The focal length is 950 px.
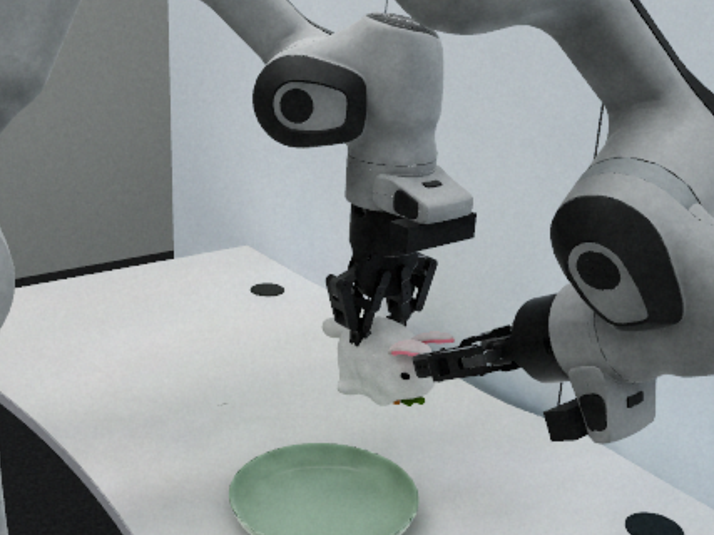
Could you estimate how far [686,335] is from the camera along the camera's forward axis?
2.209 ft

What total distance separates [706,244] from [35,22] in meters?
0.446

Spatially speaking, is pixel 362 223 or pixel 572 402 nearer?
pixel 572 402

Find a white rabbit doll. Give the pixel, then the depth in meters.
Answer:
(375, 360), 0.967 meters

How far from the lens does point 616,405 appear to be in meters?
0.754

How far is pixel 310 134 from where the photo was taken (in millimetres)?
883

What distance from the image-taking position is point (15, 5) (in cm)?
50.1

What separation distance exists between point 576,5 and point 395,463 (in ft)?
1.903

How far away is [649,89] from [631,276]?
5.85 inches

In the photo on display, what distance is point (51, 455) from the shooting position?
2.444 meters

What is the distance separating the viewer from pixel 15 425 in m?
2.575

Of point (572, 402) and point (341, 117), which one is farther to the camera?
point (341, 117)

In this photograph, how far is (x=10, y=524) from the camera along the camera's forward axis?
216.2 centimetres

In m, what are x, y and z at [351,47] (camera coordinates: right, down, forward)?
(-0.005, -0.202, 0.874)

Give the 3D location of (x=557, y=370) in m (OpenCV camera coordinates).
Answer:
(0.163, 0.084, 0.784)

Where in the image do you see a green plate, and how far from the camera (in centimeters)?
(350, 517), 100.3 centimeters

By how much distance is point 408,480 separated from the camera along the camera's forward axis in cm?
103.9

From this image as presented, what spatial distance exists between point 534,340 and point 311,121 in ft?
0.936
